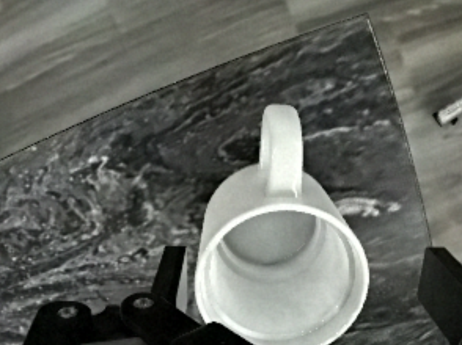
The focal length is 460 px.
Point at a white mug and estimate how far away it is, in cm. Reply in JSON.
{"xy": [266, 264], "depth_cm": 32.3}
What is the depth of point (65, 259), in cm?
34.6
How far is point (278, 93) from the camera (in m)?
0.309
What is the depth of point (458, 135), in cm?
128.2
